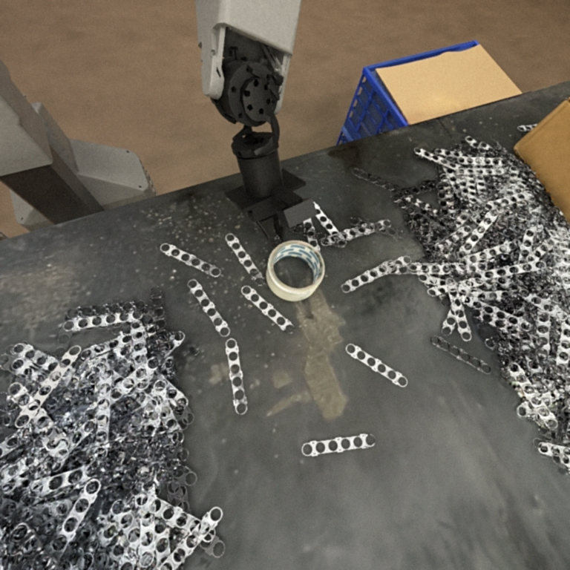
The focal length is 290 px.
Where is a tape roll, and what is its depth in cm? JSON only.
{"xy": [295, 248], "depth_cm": 50.7}
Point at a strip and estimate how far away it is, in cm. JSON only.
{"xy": [35, 418], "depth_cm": 38.6}
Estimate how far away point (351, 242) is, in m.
0.565
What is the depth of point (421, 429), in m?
0.471
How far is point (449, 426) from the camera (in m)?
0.478
